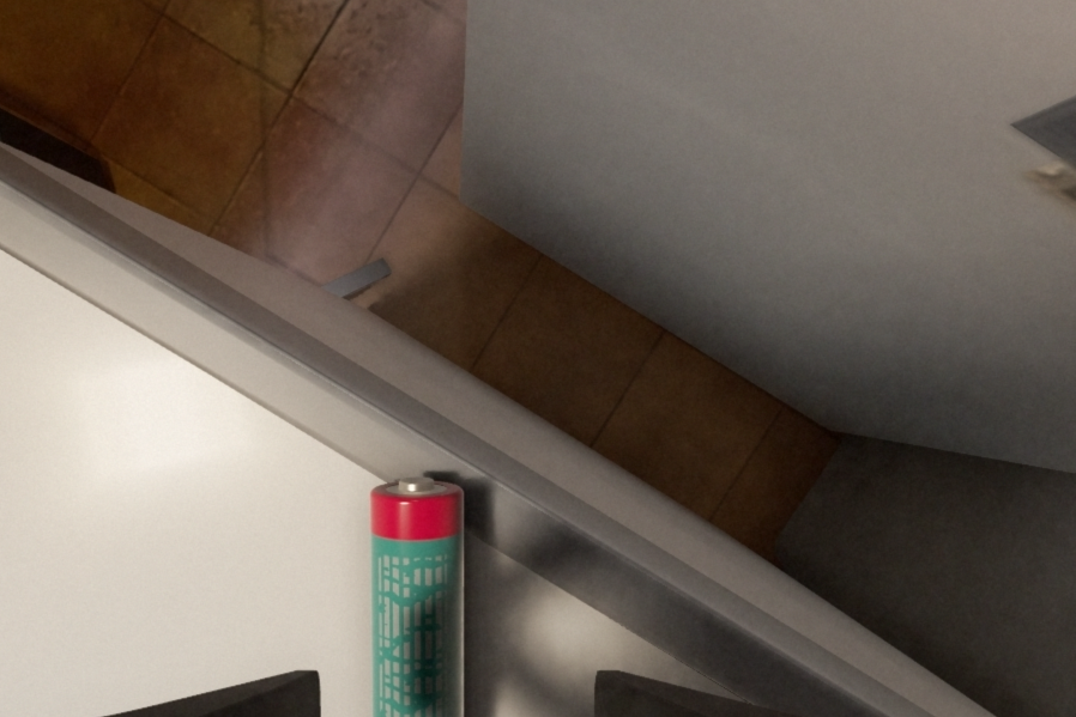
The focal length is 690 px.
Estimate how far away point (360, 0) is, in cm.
91.1
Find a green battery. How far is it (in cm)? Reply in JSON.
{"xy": [398, 551], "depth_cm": 9.8}
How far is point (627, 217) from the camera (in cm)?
59.6
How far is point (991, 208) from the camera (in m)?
0.311
